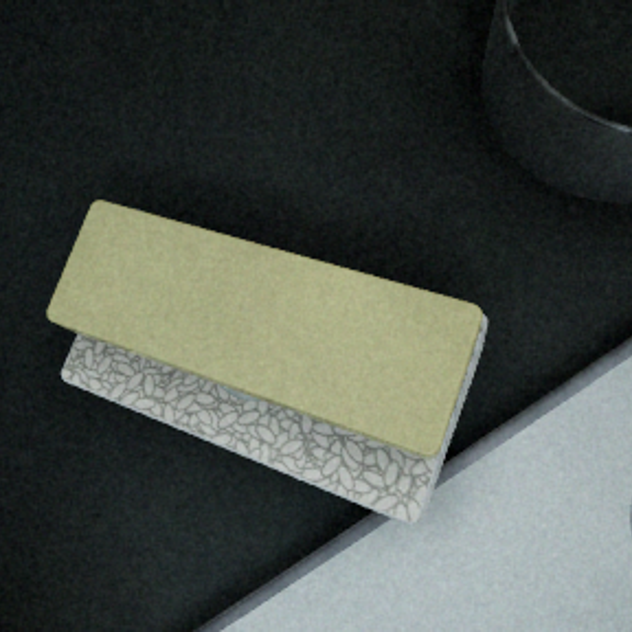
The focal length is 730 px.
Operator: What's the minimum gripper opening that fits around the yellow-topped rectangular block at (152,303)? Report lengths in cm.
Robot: 2.5 cm.
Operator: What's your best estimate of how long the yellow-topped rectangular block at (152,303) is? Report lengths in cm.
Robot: 7.1 cm.
